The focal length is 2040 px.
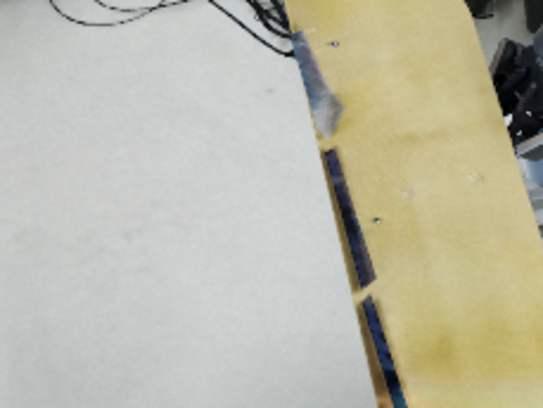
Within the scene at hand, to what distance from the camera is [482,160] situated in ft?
6.062

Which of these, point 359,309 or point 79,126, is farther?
point 79,126

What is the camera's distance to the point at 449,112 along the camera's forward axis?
188.9 centimetres

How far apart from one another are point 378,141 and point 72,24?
1.624 metres

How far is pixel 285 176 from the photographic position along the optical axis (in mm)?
3150

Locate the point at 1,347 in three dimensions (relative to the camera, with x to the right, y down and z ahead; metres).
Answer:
(-0.402, 0.213, 3.041)

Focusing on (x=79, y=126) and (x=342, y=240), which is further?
(x=79, y=126)

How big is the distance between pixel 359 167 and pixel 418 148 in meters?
0.057

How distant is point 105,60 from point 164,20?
0.123 meters

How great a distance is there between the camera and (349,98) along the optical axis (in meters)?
1.920

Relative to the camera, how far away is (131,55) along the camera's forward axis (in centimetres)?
336.3

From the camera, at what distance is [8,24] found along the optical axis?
11.333 ft

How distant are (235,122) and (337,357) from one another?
1.607ft

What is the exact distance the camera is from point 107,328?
302.9 cm

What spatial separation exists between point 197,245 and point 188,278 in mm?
62

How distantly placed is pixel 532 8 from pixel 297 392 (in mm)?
745

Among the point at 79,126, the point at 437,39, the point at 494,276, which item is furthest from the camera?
the point at 79,126

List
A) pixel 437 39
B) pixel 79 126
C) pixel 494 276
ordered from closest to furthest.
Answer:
pixel 494 276, pixel 437 39, pixel 79 126

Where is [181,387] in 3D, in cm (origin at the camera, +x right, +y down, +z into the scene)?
(-13.0, 26.5, 294.2)

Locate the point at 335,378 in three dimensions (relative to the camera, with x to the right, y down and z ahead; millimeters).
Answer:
(91, 249, 2907)

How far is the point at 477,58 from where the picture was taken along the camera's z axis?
1.924 meters

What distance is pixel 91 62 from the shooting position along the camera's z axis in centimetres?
336.8
